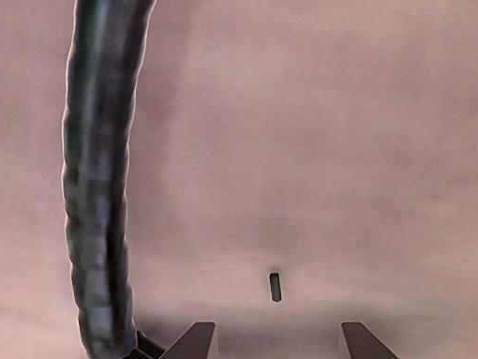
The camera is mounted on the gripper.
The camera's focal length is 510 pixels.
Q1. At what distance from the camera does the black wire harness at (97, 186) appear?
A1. It's roughly 9.6 centimeters from the lens.

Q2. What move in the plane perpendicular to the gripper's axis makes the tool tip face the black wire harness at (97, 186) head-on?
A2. You'd go 3.4 centimeters to the left and 3.1 centimeters up.

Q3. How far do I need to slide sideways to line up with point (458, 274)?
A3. From here, 4.2 centimeters to the right.

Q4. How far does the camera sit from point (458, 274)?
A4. It's 11.9 centimeters away.

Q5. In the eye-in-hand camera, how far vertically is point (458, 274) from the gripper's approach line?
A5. Jog 0.4 centimeters up.

